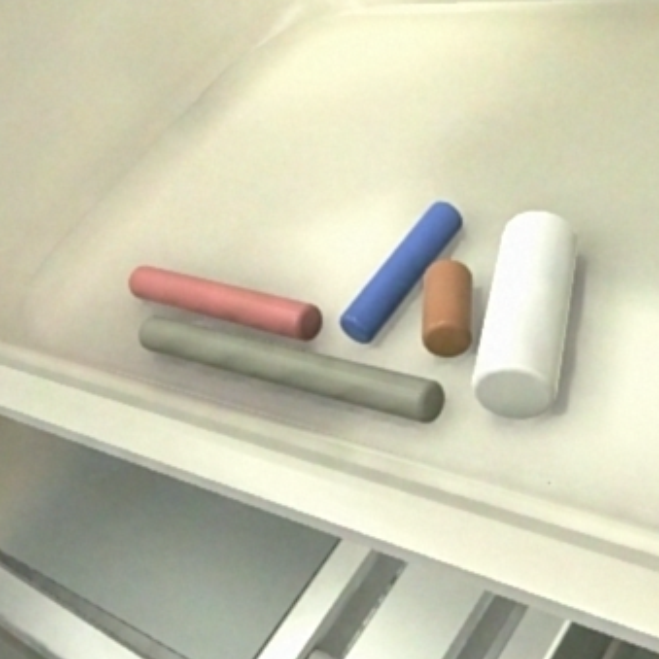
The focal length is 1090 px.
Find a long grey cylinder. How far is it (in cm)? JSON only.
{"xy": [407, 399], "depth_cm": 23.9}
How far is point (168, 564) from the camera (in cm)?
24.9
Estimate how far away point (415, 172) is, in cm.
31.2
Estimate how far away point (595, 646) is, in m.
0.221
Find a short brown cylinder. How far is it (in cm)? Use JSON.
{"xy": [442, 333], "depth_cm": 24.8}
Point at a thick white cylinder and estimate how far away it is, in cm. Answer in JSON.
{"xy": [529, 321], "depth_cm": 23.0}
